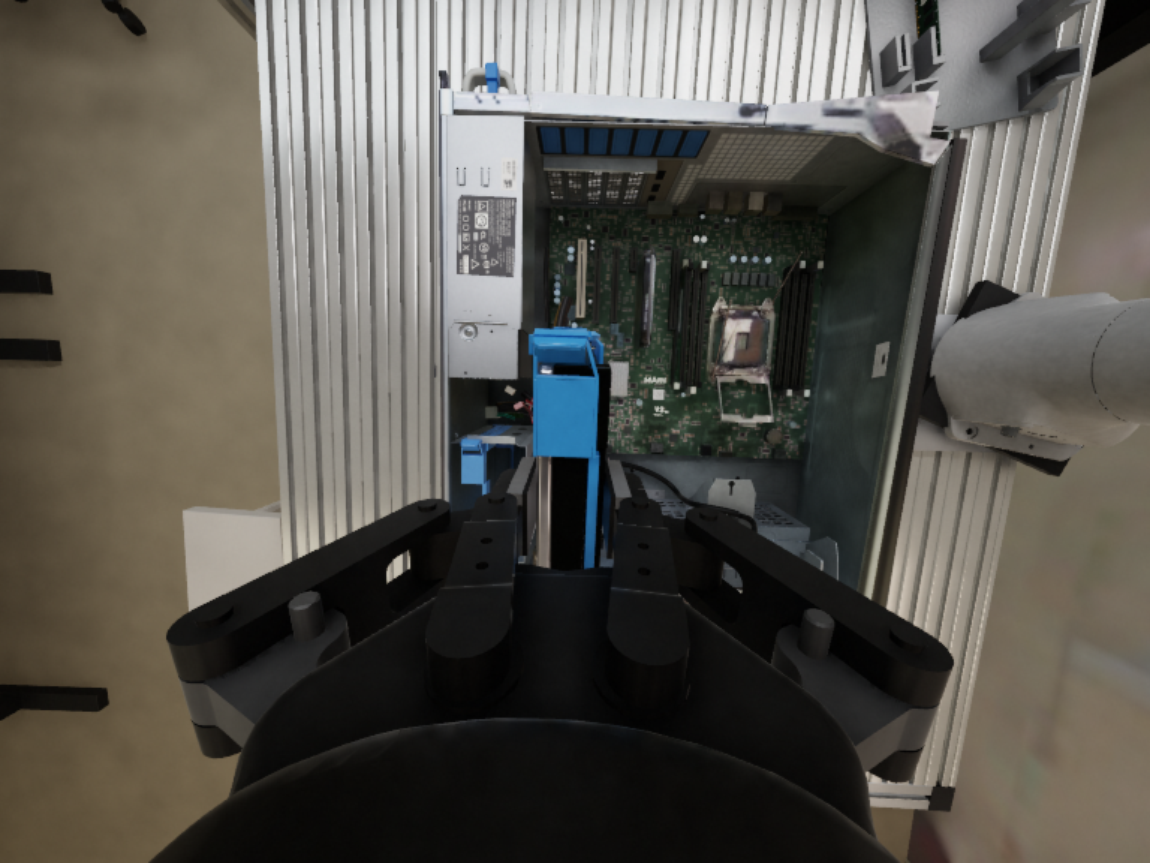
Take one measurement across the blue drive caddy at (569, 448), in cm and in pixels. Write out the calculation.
Actual size: about 2.5 cm
Edges: (533, 449), (607, 447)
Size in pixels = sqrt((607 - 533)^2 + (449 - 447)^2) = 74 px
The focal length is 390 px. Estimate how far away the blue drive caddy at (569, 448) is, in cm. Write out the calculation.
Depth = focal length * actual size / size in pixels = 390 * 2.5 / 74 = 13.2 cm
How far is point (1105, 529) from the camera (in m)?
0.987
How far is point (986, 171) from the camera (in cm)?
47.9
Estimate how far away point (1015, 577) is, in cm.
118.6
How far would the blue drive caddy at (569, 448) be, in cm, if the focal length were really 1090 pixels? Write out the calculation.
Depth = focal length * actual size / size in pixels = 1090 * 2.5 / 74 = 36.8 cm
